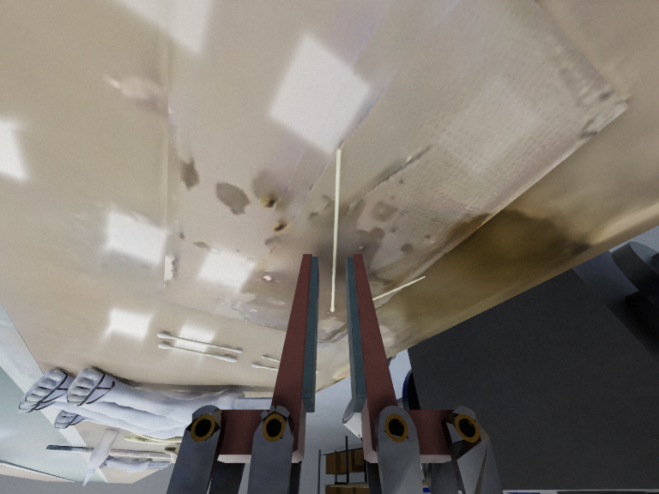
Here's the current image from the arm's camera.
| range to the glue bottle at <102, 448> | 49.5 cm |
| point <470, 193> or point <498, 370> nearer camera | point <470, 193> |
| the long thin stick at <336, 196> z-depth | 10.4 cm |
| point <275, 134> camera depth | 8.8 cm |
| the long thin stick at <336, 196> / the glue bottle at <102, 448> distance | 74.8 cm |
| point <241, 271> depth value | 14.3 cm |
| farther from lens, point <626, 298> or point <537, 8> | point <626, 298> |
| point <362, 233> distance to camera | 12.1 cm |
